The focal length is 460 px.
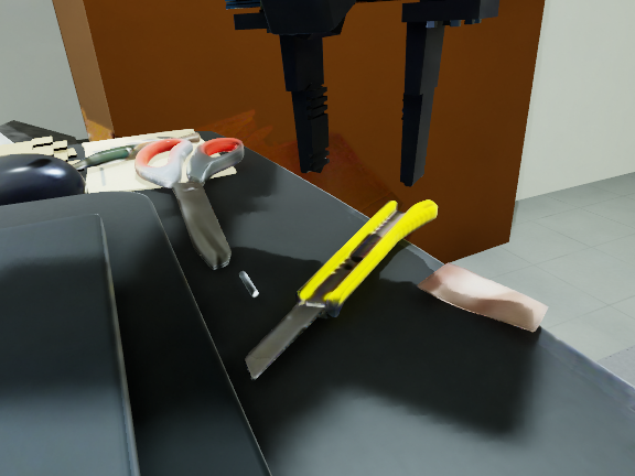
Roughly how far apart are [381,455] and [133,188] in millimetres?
295

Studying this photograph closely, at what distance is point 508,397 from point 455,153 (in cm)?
152.3

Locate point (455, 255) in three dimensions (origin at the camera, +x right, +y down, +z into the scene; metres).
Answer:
(0.531, 0.066, 1.772)

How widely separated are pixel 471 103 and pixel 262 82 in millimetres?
742

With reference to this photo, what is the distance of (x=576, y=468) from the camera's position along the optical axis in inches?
5.02

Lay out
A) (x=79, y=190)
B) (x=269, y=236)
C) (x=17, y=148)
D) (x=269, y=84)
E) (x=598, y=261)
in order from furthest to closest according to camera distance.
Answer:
(x=598, y=261), (x=269, y=84), (x=17, y=148), (x=79, y=190), (x=269, y=236)

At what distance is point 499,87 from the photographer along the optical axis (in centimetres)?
156.4

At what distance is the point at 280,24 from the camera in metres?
0.150

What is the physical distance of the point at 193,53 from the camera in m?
1.065

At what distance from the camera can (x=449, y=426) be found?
142 millimetres

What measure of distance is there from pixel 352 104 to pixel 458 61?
1.307 ft

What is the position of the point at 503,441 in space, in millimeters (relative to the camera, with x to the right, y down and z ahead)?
(55, 60, 137)

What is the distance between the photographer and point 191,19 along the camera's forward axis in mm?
1036

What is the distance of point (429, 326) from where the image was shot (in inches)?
7.38

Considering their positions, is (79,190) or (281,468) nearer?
(281,468)

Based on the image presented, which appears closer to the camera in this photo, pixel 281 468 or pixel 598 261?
pixel 281 468

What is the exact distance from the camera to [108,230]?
0.245 meters
